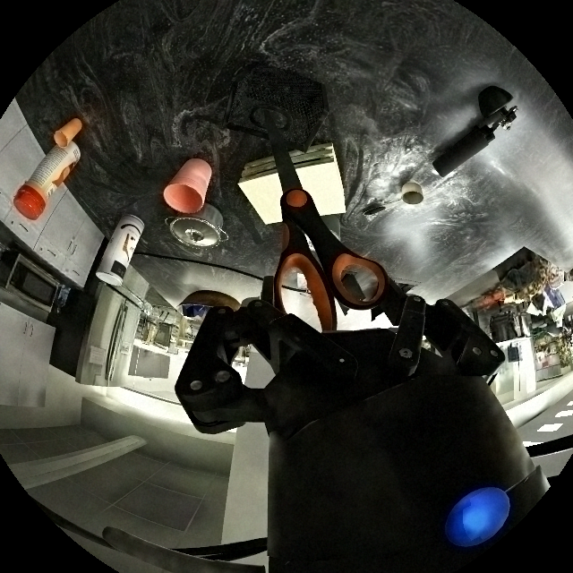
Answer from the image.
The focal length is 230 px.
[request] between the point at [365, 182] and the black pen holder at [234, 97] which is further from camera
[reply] point at [365, 182]
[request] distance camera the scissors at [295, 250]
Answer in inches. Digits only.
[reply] 5.9
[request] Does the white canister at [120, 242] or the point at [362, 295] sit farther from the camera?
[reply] point at [362, 295]
